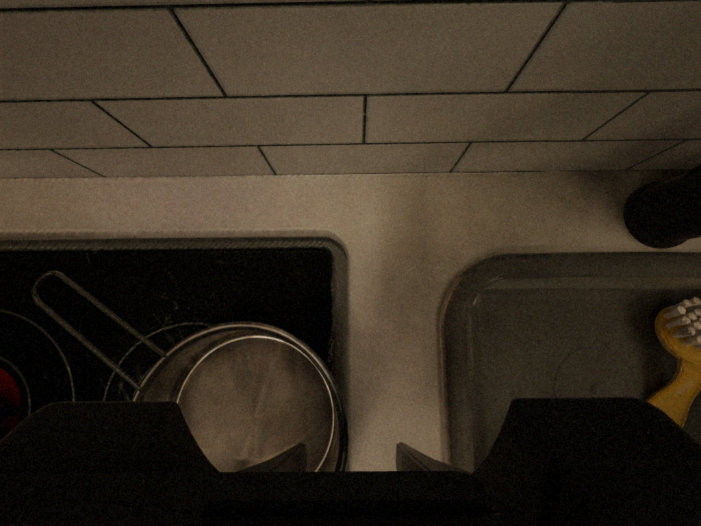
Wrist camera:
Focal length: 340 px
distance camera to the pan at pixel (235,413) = 0.17 metres
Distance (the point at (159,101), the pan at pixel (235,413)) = 0.15 metres
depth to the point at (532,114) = 0.13 metres
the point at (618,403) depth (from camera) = 0.05 metres
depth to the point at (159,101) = 0.12 metres
